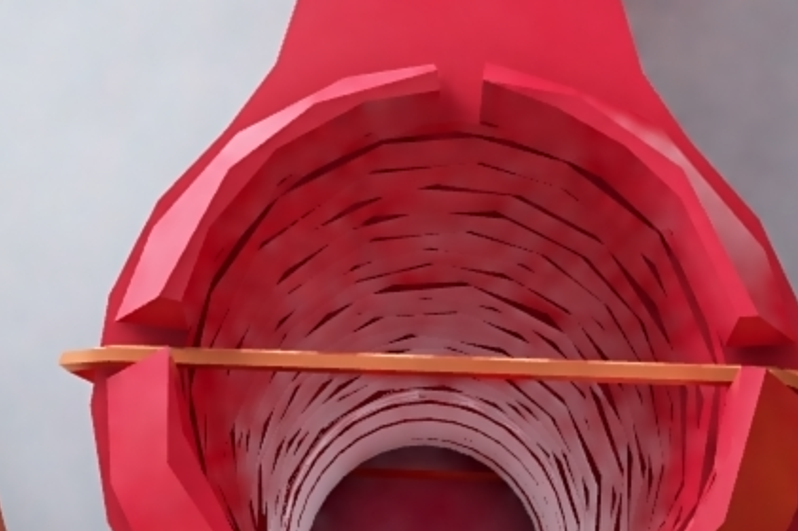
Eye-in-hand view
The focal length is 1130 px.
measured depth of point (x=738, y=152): 0.16 meters
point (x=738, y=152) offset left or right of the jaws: 0.04 meters right
